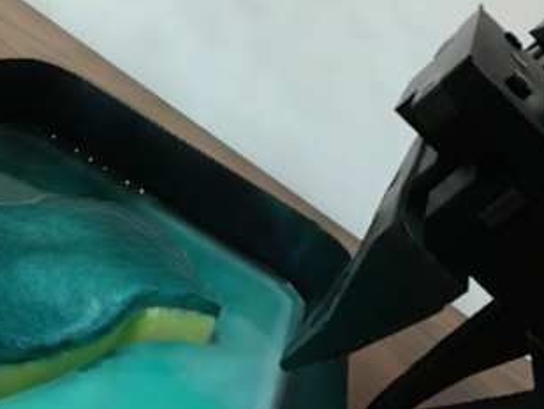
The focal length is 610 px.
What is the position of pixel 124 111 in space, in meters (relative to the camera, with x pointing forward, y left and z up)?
(0.307, 0.076, 0.047)

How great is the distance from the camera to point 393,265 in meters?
0.13

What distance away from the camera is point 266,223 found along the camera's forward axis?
1.012ft

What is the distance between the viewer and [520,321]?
0.407 feet

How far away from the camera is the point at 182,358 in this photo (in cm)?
20.6

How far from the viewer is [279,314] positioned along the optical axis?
27.7cm

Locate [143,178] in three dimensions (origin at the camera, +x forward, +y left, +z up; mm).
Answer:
(308, 66, 13)

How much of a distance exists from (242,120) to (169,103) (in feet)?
0.24

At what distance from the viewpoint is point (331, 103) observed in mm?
503

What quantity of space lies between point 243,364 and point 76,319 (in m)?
0.08

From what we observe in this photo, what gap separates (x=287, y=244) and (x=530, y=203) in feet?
0.66

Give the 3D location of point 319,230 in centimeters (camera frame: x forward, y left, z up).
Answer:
(30.8, -2.3, -1.3)

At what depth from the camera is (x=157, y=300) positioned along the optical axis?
200 millimetres

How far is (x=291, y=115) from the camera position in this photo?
0.52m

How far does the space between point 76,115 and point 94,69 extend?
0.23m

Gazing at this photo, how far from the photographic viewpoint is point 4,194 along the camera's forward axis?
0.756 feet

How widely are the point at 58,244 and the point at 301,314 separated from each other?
5.32 inches
